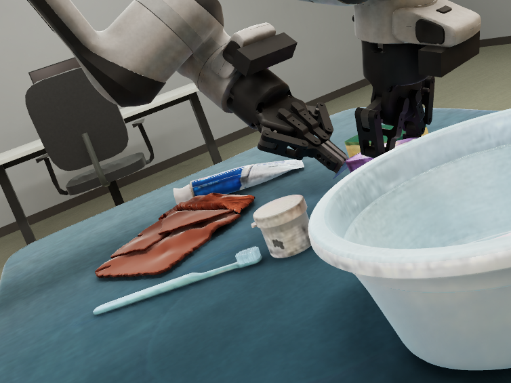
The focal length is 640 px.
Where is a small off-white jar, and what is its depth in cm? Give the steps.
Location: (285, 238)
Edges: (284, 223), (297, 254)
Size in pixels = √((297 − 284)² + (254 − 223)²) = 34 px
Physical size ≈ 3.4 cm
Distance = focal length × physical size / size in pixels = 640 × 3.4 / 34 = 64.0 cm
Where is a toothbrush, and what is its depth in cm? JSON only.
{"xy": [249, 255], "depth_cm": 64.6}
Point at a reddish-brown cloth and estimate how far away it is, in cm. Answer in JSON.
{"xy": [169, 230], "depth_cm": 80.3}
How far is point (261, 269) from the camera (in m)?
0.63
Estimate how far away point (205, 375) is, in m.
0.47
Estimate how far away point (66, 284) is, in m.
0.80
